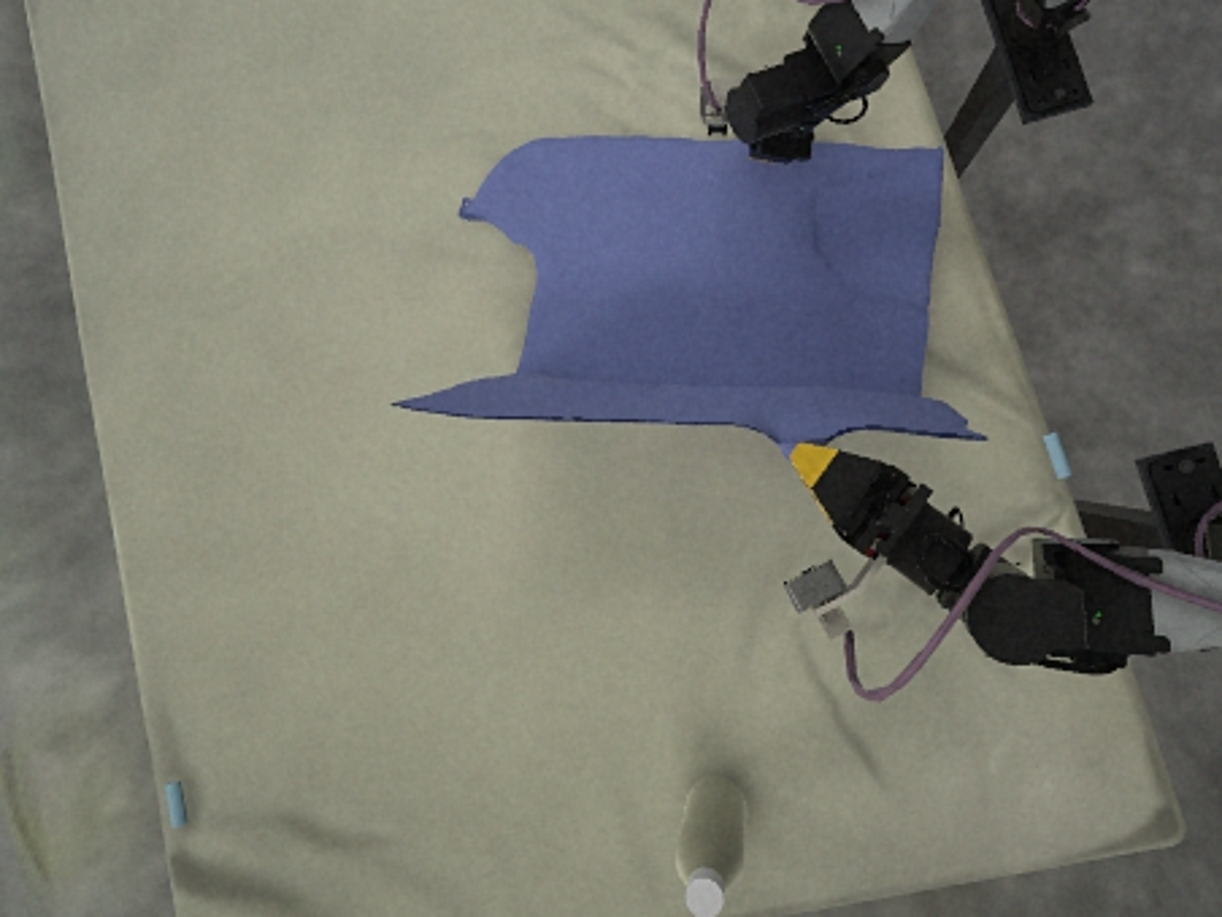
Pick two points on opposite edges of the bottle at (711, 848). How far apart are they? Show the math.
Actual size ≈ 6.8 cm
Edge pixels: (675, 848), (745, 848)
Size in pixels = 745 − 675 = 70 px
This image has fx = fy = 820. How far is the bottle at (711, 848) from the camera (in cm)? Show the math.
Distance from the camera = focal length × actual size / size in pixels = 820 × 6.8 / 70 = 79.7 cm
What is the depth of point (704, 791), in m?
0.89
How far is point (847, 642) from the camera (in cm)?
63.4
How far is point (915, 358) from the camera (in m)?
0.96
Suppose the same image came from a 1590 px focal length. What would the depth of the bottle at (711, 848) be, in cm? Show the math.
Distance from the camera = focal length × actual size / size in pixels = 1590 × 6.8 / 70 = 154.5 cm
